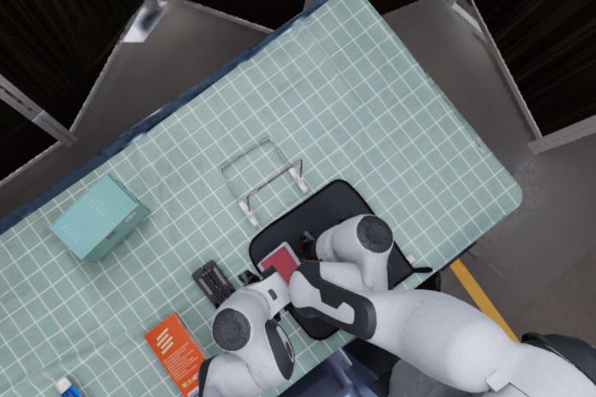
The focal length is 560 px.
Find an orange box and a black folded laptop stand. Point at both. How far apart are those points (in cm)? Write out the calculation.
Orange box: pixel (189, 357), depth ≈ 123.8 cm
Black folded laptop stand: pixel (210, 294), depth ≈ 128.4 cm
Gap across the image ≈ 13.6 cm
Depth gap = 128.4 - 123.8 = 4.6 cm
Distance = sqrt(gap across the image^2 + depth gap^2) = sqrt(13.6^2 + 4.6^2) = 14.4 cm
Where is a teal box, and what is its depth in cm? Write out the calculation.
Position in the image: (87, 234)
Edge pixels: (70, 248), (129, 191)
Span in the image = sqrt((129 - 70)^2 + (248 - 191)^2) = 82 px
Actual span ≈ 16.5 cm
Distance = focal length * actual span / span in the image = 560 * 16.5 / 82 = 112.7 cm
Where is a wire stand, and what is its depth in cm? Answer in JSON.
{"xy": [244, 208], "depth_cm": 131.6}
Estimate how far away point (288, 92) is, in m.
1.357
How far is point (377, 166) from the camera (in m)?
1.349
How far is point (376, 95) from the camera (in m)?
1.365
